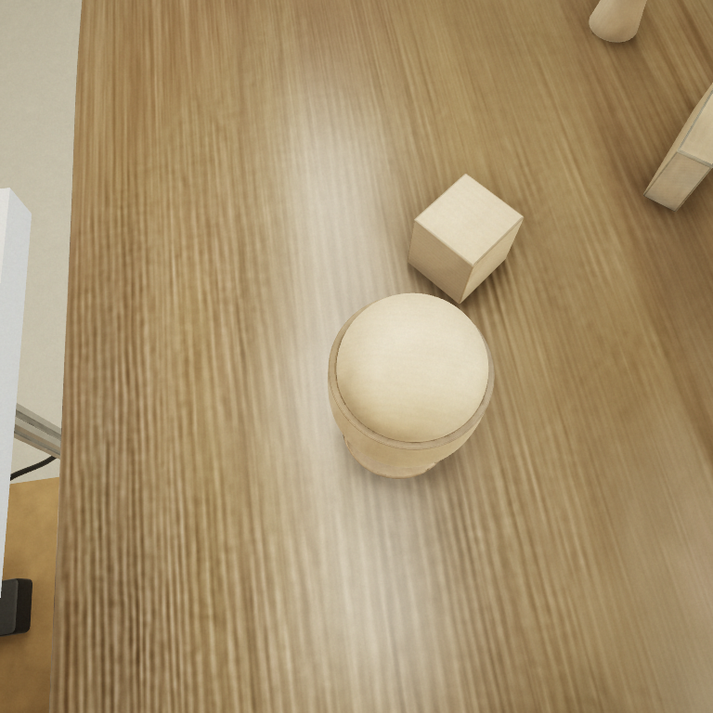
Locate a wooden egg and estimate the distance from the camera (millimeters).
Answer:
(416, 369), 143 millimeters

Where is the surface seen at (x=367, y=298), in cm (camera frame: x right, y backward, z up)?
(0.4, -23.7, 2.4)

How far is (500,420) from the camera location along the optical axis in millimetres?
218

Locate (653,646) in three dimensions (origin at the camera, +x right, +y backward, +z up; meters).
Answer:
(0.096, -0.190, -0.094)

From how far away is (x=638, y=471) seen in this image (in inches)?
8.32

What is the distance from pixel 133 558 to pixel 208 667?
0.044 metres

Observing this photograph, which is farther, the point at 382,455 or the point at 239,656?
the point at 239,656

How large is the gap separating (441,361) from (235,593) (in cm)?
11.1

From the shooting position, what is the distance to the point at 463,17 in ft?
0.983

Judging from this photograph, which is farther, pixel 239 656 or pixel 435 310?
pixel 239 656

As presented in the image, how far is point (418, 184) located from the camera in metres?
0.259

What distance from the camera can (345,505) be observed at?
0.675 feet

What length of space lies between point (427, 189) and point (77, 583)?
20.4 cm

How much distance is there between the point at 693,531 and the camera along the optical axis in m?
0.204

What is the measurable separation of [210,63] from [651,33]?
222 millimetres

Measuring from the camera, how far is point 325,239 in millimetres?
248

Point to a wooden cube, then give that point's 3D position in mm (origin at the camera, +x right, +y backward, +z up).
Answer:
(488, 230), at (49, -215, 46)

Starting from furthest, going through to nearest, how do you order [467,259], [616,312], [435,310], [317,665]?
[616,312], [467,259], [317,665], [435,310]

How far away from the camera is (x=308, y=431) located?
21.6cm

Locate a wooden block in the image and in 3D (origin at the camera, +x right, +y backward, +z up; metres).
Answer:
(686, 164), at (0.132, -0.234, 0.077)
